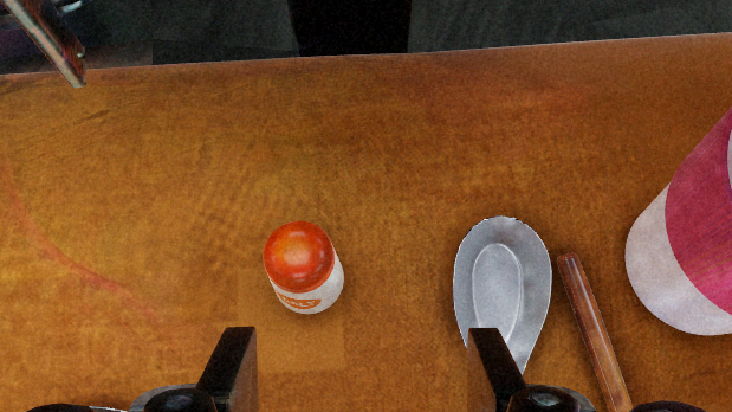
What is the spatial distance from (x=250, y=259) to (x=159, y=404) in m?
0.216

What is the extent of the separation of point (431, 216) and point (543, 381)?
0.093m

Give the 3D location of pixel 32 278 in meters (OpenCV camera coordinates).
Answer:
(-0.159, 0.035, 0.326)

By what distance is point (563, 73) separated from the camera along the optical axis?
39.0 cm

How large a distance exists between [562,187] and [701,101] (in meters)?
0.096

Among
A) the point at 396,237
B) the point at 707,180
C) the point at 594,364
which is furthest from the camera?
the point at 396,237

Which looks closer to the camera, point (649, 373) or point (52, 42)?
point (52, 42)

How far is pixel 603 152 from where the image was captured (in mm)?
350

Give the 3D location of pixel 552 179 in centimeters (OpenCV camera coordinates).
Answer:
(9.4, -1.3, 34.4)

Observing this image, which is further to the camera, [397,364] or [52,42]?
[397,364]

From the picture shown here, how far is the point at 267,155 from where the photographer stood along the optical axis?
355 millimetres

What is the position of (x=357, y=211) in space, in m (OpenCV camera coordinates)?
(-0.004, 0.003, 0.339)

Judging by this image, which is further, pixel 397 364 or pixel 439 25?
pixel 439 25

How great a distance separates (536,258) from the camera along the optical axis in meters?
0.313

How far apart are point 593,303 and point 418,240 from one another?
0.281 ft

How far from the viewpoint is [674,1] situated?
0.868m

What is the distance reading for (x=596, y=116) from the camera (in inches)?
14.25

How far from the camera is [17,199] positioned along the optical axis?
34.3 cm

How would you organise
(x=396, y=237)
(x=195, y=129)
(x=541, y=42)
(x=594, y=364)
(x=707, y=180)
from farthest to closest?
(x=541, y=42)
(x=195, y=129)
(x=396, y=237)
(x=594, y=364)
(x=707, y=180)

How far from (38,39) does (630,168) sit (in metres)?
0.272

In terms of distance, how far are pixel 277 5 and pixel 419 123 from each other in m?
0.571

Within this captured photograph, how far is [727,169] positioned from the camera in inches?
8.47

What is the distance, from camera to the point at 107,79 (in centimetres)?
40.0
